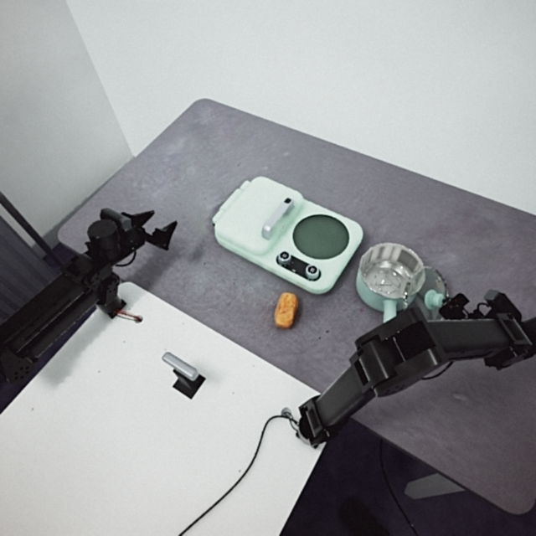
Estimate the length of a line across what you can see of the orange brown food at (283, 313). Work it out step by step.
Physical size ≈ 8.9 cm
Opposite edges: (280, 327), (290, 294)
Size in pixels = √((290 - 280)² + (327 - 294)²) = 34 px
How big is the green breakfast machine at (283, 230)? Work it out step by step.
Physical size ≈ 39.1 cm
Opposite edges: (226, 201), (346, 264)
Size in pixels = √((346 - 226)² + (264 - 201)²) = 136 px
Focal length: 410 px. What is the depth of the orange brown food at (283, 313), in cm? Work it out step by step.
Distance from the camera = focal length · physical size / size in pixels = 410 · 8.9 / 34 = 107.3 cm
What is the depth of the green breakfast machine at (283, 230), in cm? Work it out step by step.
Distance from the camera = focal length · physical size / size in pixels = 410 · 39.1 / 136 = 117.9 cm
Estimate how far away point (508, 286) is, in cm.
107.6
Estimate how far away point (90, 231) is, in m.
0.916
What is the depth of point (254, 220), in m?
1.124
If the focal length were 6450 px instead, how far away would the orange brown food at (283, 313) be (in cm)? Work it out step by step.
Distance from the camera = focal length · physical size / size in pixels = 6450 · 8.9 / 34 = 1688.4 cm
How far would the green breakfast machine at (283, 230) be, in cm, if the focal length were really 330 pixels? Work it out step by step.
Distance from the camera = focal length · physical size / size in pixels = 330 · 39.1 / 136 = 94.9 cm
